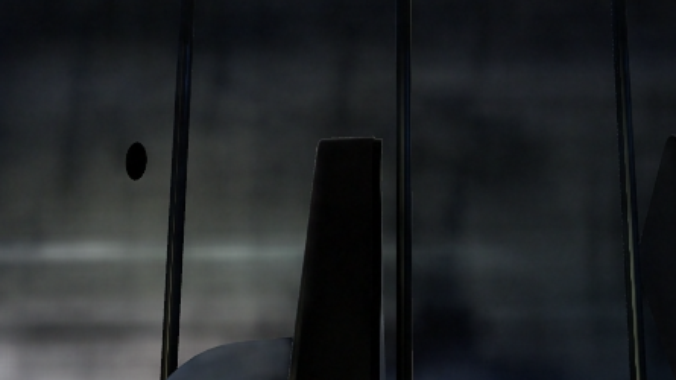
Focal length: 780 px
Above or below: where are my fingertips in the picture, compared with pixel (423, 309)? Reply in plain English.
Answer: In the picture, the fingertips are above pixel (423, 309).
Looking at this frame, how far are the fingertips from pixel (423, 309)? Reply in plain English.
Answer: The gap from the gripper tips to pixel (423, 309) is around 5.1 centimeters.
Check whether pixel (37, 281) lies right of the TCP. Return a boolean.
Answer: False
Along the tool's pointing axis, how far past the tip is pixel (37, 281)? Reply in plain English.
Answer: Depth-wise, along the approach, pixel (37, 281) lies in front of the fingers by 2.5 centimeters.
